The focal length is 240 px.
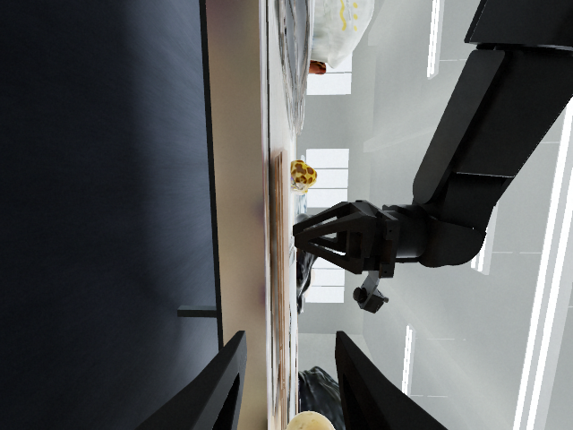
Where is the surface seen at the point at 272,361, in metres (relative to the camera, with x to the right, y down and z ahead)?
(-0.008, 0.087, 0.140)

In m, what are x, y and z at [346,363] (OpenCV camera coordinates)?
(0.021, 0.050, 0.080)

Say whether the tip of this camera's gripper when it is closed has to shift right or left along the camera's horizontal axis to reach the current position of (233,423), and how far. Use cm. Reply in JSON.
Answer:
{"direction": "left", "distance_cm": 2.0}

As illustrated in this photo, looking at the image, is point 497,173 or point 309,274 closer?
point 497,173

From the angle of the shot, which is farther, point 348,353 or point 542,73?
point 542,73

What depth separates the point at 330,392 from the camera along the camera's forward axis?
1.04 meters

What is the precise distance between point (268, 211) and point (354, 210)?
0.590 ft

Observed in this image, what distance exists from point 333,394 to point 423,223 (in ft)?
3.62

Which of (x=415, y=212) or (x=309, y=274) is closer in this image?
(x=415, y=212)

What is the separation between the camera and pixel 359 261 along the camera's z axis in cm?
25.2

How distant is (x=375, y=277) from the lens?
11.50 inches

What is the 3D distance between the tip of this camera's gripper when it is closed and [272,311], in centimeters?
3.6

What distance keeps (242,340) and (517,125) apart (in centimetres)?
27.8

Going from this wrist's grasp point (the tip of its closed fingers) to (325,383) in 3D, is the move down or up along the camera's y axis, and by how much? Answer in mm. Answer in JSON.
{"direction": "down", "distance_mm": 735}

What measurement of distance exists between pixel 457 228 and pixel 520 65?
145 mm

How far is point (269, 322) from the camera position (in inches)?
5.44

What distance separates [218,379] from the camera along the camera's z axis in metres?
0.07

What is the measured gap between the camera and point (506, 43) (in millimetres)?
181

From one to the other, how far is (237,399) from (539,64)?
0.29 metres

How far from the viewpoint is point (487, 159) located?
22.4cm

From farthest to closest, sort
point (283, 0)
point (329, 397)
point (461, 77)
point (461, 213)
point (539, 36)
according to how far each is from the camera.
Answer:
point (329, 397)
point (461, 213)
point (461, 77)
point (539, 36)
point (283, 0)

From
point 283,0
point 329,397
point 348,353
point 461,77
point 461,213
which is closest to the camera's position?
point 348,353

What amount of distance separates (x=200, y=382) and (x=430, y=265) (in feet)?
0.89

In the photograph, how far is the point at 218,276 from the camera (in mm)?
228

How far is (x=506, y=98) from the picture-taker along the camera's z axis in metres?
0.19

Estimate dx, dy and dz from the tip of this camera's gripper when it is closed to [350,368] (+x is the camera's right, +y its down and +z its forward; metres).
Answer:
(0.019, -0.005, -0.024)

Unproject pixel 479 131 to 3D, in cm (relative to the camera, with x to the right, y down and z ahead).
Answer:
(17.1, -7.4, 20.9)
